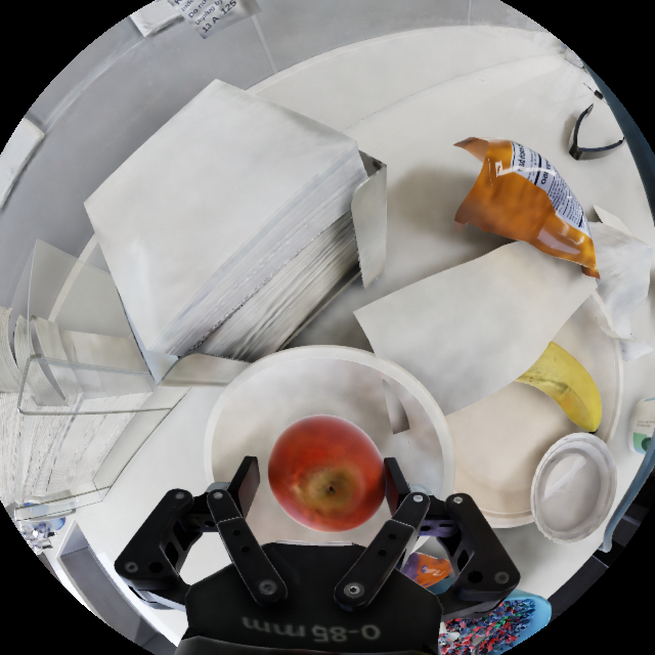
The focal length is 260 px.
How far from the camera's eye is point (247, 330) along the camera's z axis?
140mm

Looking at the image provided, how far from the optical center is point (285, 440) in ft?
0.428

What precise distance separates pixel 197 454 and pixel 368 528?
0.537 feet

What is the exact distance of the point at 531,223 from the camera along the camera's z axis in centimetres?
13.6

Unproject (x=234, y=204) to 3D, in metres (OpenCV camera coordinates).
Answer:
(-0.038, -0.050, 0.091)

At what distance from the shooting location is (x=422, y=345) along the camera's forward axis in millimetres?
134

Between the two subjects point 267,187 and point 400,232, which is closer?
point 267,187

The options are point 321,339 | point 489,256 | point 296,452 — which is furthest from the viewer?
point 321,339

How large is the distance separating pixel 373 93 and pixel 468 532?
1.299 feet

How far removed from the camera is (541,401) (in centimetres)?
15.1

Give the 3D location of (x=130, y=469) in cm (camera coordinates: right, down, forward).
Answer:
(-23.7, 17.0, 20.8)

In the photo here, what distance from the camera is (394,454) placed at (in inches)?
6.58

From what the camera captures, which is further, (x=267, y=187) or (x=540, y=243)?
(x=540, y=243)

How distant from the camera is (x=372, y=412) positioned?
177 mm

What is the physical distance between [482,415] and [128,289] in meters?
0.237

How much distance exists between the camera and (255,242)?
92 millimetres
